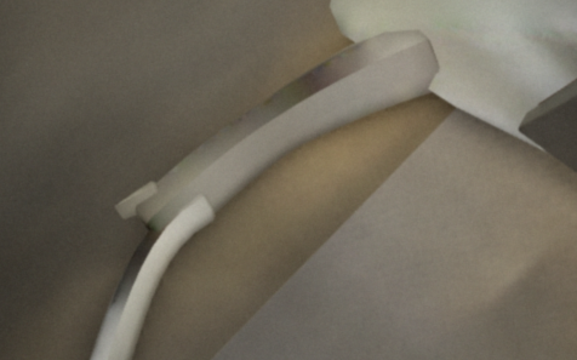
**What's the camera depth reading for the surface at (x=393, y=196)?**
That's 11.7 in.

**At what distance from the camera does the surface at (x=251, y=101) appear?**
It's about 11.7 in away.

**Compute the norm of the vector from the surface at (x=501, y=348) to the surface at (x=3, y=290).**
Around 4.0 in.

**Quick one: depth of the surface at (x=62, y=38)?**
It's 10.2 in away.

**How far into the scene is the surface at (x=218, y=116), counting from the camera?**
Estimated at 11.5 in.

